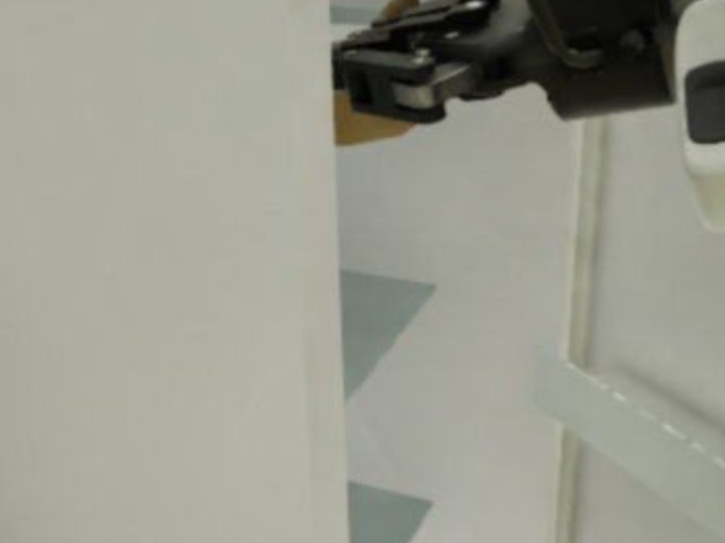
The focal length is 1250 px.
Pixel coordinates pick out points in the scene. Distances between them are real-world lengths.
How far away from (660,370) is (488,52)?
0.463 metres

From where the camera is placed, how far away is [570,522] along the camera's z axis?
104.3 centimetres

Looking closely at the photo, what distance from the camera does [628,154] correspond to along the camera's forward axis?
878mm

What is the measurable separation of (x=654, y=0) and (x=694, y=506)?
1.306 ft

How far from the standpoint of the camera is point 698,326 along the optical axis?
0.866 meters

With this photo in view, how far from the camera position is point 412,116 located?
50.8 centimetres

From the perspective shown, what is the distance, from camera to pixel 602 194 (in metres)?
0.911

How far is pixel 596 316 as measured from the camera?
37.55 inches

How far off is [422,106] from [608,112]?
3.18 inches

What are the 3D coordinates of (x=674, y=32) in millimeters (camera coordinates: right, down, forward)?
(117, -90, 492)

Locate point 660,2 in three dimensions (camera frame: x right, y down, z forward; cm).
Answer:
(11.1, -10.1, 49.1)

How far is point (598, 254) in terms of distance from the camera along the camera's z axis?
3.060 feet

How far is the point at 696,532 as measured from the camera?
924 millimetres

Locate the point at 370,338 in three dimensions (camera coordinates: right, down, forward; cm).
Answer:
(0.5, 4.9, 92.2)

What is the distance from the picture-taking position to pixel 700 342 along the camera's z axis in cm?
86.8
